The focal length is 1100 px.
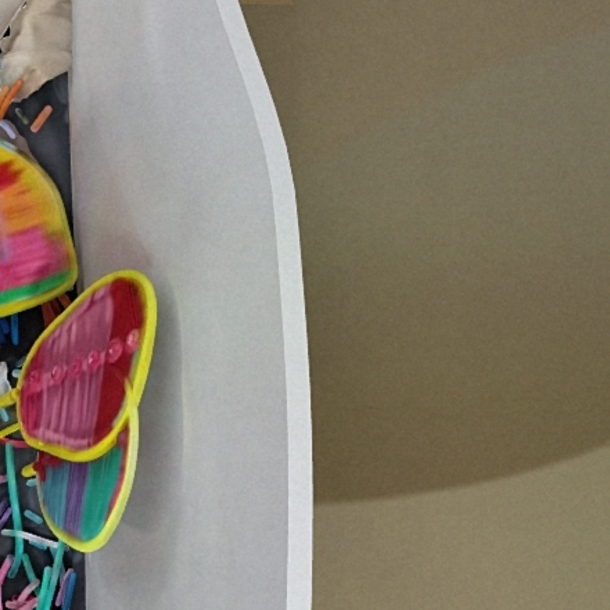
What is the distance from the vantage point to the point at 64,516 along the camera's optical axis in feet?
2.880

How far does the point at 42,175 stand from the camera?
1051mm

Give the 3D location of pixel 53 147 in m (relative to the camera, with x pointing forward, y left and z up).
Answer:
(1.098, 0.255, 0.159)

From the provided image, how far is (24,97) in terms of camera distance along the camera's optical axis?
109.5 cm

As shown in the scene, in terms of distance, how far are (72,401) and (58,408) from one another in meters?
0.021

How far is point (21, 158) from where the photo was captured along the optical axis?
1.045m

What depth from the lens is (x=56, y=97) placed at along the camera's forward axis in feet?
3.650

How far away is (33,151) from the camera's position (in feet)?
3.585

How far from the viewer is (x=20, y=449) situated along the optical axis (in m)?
1.015

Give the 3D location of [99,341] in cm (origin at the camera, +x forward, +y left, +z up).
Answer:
(86.0, 16.3, -2.9)

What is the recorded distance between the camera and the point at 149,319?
82.3 centimetres
